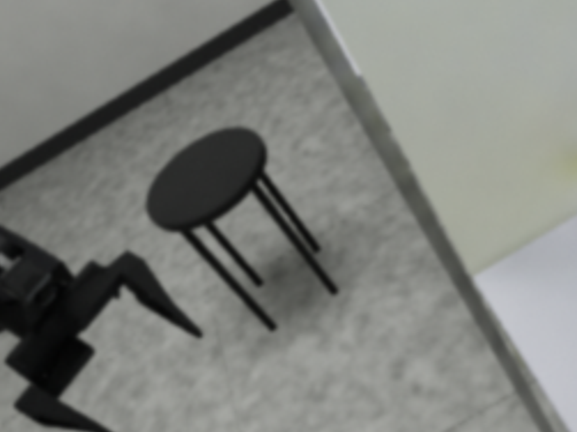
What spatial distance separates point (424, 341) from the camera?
1755 millimetres

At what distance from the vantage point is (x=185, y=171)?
1.899 m

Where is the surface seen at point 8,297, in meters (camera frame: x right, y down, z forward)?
(-0.214, 0.065, 0.632)

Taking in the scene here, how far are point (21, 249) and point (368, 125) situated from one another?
0.351m

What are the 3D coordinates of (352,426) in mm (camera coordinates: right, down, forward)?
(146, 473, 1696)

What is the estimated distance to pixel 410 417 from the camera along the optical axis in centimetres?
163.2

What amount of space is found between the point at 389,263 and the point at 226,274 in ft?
1.386

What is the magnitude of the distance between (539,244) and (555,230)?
24mm

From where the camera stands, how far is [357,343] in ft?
6.094

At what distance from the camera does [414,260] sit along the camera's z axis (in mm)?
1949

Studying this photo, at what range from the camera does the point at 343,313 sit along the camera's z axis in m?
1.951

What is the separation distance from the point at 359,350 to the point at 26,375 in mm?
1270

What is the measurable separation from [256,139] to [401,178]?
102.1 cm

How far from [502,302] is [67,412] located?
16.96 inches

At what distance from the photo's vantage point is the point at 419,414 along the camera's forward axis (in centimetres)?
162.3

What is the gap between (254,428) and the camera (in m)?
1.843

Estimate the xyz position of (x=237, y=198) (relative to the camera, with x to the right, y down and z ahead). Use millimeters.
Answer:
(-106, -36, 1734)

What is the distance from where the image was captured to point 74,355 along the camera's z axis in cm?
66.0
